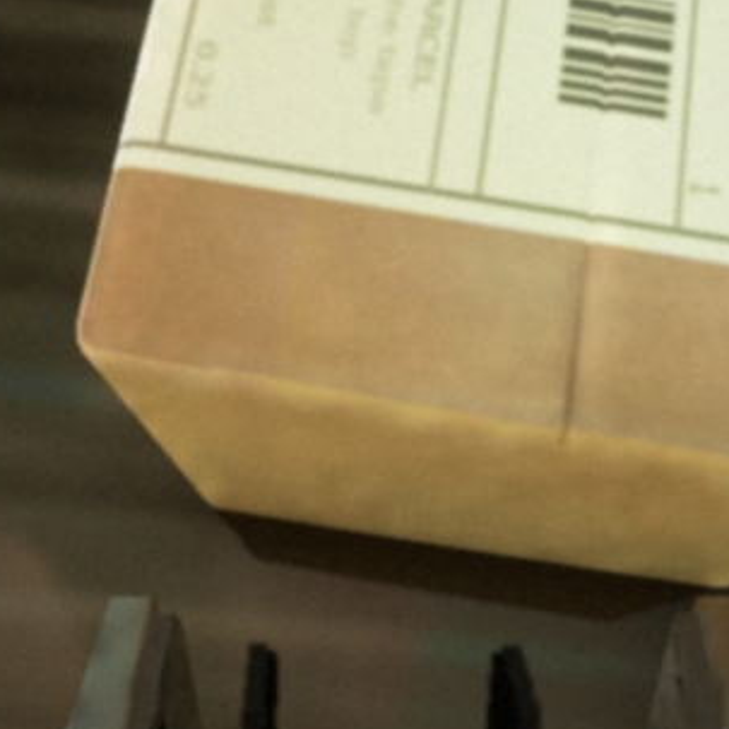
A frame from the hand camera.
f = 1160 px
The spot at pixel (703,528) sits thirteen centimetres from the camera.
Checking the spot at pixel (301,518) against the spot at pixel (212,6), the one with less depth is the spot at pixel (212,6).
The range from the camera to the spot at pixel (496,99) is eleven centimetres.
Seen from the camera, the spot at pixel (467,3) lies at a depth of eleven centimetres.
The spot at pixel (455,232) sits ten centimetres from the camera.
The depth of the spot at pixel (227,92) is eleven centimetres.
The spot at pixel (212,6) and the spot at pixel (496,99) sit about three centimetres from each other.
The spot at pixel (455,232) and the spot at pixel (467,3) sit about two centimetres from each other.
